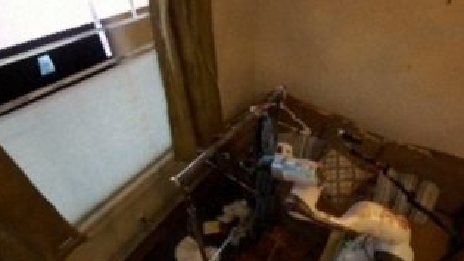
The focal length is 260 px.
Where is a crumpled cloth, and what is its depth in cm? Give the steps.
Pixel: (237, 207)
Opposite edges: (226, 222), (244, 200)
Size in pixels = √((244 - 226)² + (222 - 200)²) = 28 px
Actual size ≈ 22.6 cm
Distance = focal length × actual size / size in pixels = 260 × 22.6 / 28 = 209.9 cm
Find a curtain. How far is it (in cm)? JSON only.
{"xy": [189, 19], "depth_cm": 159.1}
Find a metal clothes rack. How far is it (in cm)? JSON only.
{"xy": [189, 168], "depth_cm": 91.3}
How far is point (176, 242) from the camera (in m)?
1.941
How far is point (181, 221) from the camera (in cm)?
206.8
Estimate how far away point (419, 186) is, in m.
2.057
